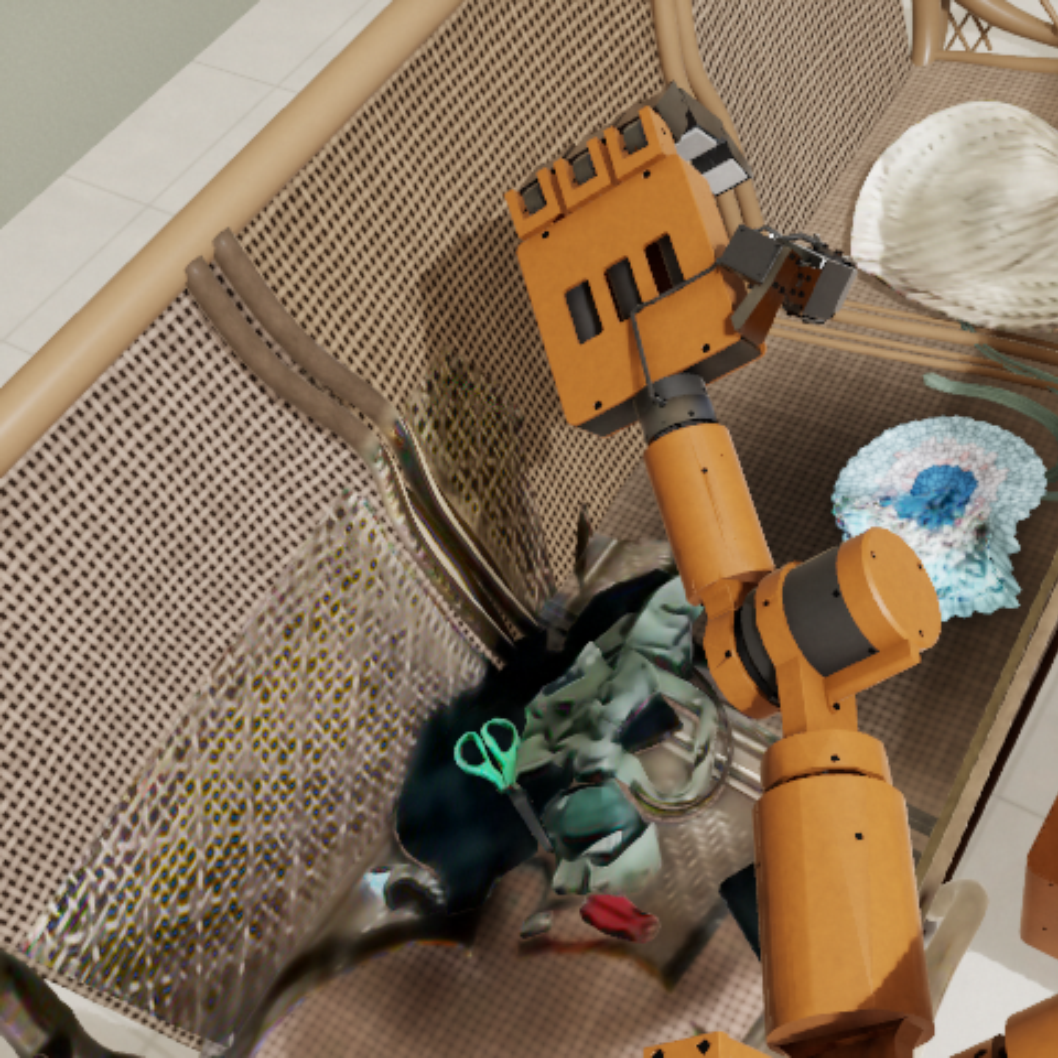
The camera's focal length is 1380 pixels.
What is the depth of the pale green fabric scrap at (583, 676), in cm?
117.5
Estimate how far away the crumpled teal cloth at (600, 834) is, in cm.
113.1
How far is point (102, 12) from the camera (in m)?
2.183
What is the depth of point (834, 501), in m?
1.263
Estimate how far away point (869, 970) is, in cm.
56.7
